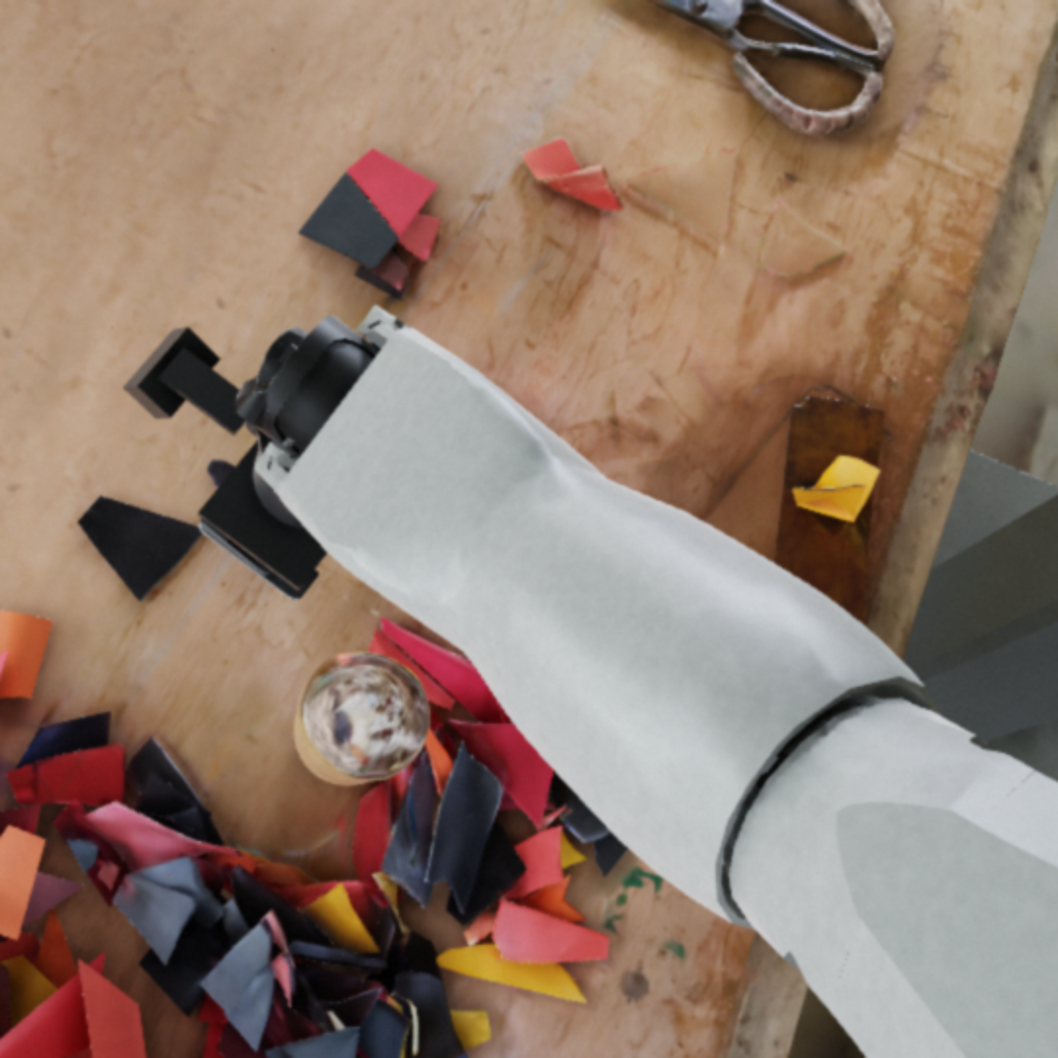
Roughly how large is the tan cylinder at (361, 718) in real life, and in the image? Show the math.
Physical span ≈ 7.1 cm
Edge pixels: (295, 718), (430, 718)
Span in the image = 430 - 295 = 135 px
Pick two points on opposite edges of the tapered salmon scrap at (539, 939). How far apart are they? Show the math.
Physical span ≈ 6.6 cm
Edge pixels: (493, 925), (600, 959)
Span in the image = sqrt((600 - 493)^2 + (959 - 925)^2) = 112 px
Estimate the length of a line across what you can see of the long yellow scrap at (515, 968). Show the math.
Physical span ≈ 7.8 cm
Edge pixels: (446, 951), (578, 984)
Span in the image = sqrt((578 - 446)^2 + (984 - 951)^2) = 136 px
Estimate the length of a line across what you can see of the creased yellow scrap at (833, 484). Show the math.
Physical span ≈ 4.3 cm
Edge pixels: (820, 512), (849, 455)
Span in the image = sqrt((849 - 820)^2 + (512 - 455)^2) = 64 px
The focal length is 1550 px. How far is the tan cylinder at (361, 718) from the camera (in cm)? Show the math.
Depth = focal length * physical span / span in the image = 1550 * 7.1 / 135 = 81.5 cm
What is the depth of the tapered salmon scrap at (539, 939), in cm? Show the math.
Depth = focal length * physical span / span in the image = 1550 * 6.6 / 112 = 91.3 cm
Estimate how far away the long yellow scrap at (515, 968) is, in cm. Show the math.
Depth = focal length * physical span / span in the image = 1550 * 7.8 / 136 = 88.9 cm
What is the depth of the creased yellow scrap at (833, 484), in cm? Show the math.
Depth = focal length * physical span / span in the image = 1550 * 4.3 / 64 = 104.1 cm
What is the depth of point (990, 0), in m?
1.11
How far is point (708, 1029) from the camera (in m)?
0.89
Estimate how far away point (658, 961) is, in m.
0.90
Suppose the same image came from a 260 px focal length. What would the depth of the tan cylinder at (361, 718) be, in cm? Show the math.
Depth = focal length * physical span / span in the image = 260 * 7.1 / 135 = 13.7 cm
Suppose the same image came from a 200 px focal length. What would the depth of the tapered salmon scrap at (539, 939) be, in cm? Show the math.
Depth = focal length * physical span / span in the image = 200 * 6.6 / 112 = 11.8 cm
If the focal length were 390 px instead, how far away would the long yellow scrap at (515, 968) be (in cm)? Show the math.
Depth = focal length * physical span / span in the image = 390 * 7.8 / 136 = 22.4 cm
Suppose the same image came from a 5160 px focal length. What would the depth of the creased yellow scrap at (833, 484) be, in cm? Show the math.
Depth = focal length * physical span / span in the image = 5160 * 4.3 / 64 = 346.7 cm
